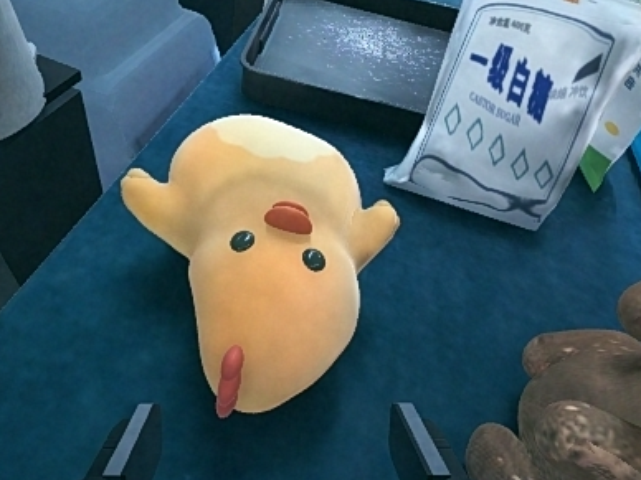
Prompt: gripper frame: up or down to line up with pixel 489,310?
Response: down

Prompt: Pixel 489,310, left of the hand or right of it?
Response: right

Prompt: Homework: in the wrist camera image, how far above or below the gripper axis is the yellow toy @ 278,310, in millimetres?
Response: 27 millimeters up

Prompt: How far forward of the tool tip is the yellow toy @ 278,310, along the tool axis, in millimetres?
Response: 38 millimeters

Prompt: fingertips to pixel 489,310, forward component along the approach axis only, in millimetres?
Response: 150 millimeters

